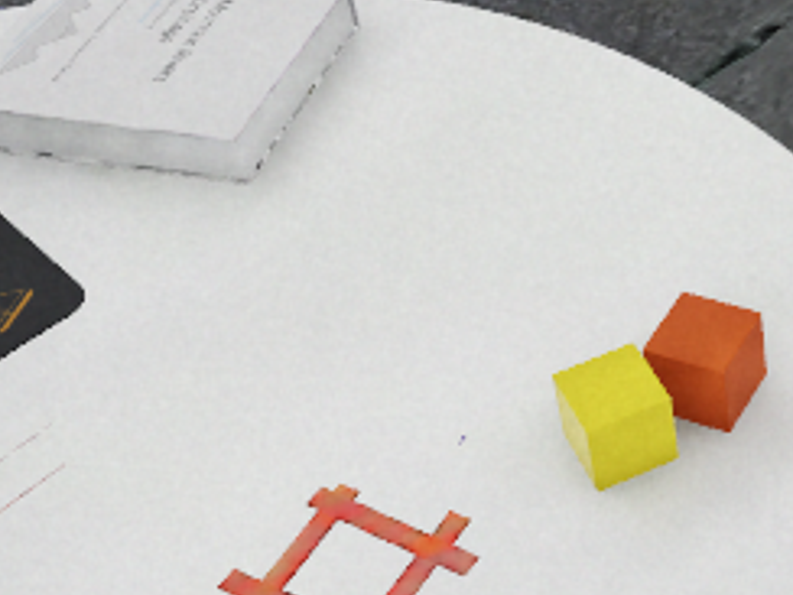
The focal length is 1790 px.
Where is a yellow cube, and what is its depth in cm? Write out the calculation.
Location: (632, 437)
Opposite edges: (593, 357), (639, 474)
Size in pixels = sqrt((639 - 593)**2 + (474 - 357)**2) = 126 px
Actual size ~ 6.8 cm
Depth = focal length * actual size / size in pixels = 1790 * 6.8 / 126 = 96.6 cm
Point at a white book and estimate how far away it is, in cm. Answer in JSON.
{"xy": [193, 112], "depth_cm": 120.3}
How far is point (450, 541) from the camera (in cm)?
96.2
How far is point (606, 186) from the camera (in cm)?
116.1
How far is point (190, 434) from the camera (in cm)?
104.2
